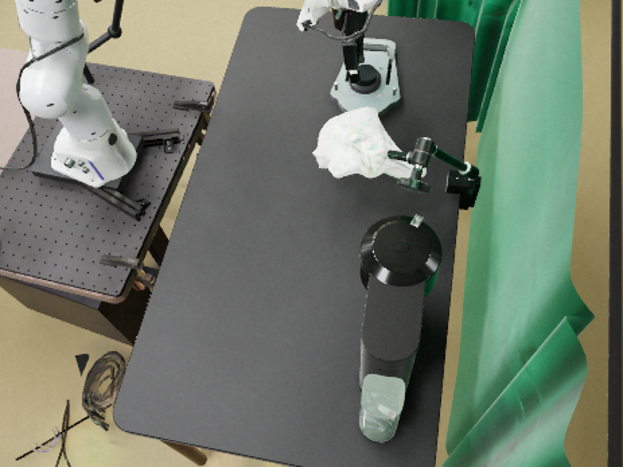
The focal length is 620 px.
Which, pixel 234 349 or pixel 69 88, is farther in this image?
pixel 234 349

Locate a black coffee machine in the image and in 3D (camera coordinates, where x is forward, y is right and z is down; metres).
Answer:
[397,290], at (1.102, 0.154, 0.101)

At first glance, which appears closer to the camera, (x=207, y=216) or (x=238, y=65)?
(x=207, y=216)

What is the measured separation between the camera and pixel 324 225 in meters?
1.515

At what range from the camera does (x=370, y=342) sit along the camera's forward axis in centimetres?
105.9

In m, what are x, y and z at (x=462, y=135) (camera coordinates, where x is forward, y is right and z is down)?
(1.619, 0.394, -0.256)

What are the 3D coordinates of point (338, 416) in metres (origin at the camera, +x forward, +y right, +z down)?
(1.291, 0.056, 0.384)

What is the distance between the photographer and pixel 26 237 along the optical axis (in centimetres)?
154.5

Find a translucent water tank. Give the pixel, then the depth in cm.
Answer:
(385,411), 106.4 cm

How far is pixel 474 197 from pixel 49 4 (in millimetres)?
1038

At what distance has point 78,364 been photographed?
84.34 inches

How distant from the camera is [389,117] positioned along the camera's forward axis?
5.453 ft

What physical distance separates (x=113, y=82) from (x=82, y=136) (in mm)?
419

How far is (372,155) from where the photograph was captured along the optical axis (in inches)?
53.61

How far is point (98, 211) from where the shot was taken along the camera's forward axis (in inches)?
61.73

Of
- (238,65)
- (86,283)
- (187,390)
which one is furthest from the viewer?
(238,65)

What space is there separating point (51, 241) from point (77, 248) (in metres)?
0.074

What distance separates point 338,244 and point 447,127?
449 millimetres

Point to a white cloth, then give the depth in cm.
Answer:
(357, 137), 135.7 cm

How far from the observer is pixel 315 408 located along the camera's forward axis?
1.302 meters
